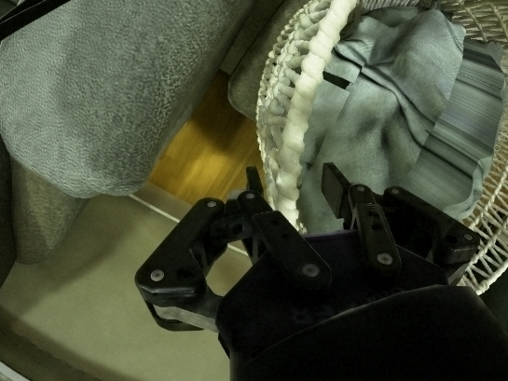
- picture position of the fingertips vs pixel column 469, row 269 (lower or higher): higher
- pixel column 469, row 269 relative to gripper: 37.4 centimetres right; 21.8 centimetres down; 4.5 centimetres forward
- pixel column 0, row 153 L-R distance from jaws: 32.3 centimetres left
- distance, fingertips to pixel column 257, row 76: 32.2 centimetres
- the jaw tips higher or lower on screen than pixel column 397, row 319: higher
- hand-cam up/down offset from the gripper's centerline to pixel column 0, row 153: 0.4 centimetres up
